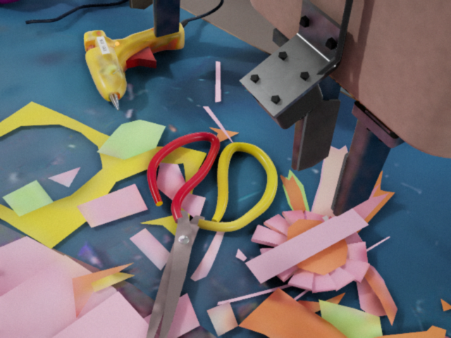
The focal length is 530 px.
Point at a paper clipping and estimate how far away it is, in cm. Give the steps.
Pixel: (220, 315)
Opposite edges: (217, 305), (228, 331)
Apparent size = sqrt((228 - 217)^2 + (331 - 305)^2) = 28 px
Actual size ≈ 2.0 cm
Distance = focal length * actual size / apparent size = 530 * 2.0 / 28 = 37.9 cm
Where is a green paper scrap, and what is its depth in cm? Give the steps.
Pixel: (142, 131)
Opposite edges: (97, 151), (165, 126)
Apparent size = sqrt((165 - 97)^2 + (151 - 126)^2) = 72 px
Actual size ≈ 6.7 cm
Distance = focal length * actual size / apparent size = 530 * 6.7 / 72 = 49.3 cm
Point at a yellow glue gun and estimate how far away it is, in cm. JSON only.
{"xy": [98, 50], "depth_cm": 53.2}
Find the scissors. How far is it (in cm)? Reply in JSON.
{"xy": [171, 297], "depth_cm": 36.4}
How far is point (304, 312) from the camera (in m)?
0.36
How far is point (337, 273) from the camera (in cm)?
38.4
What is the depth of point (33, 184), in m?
0.43
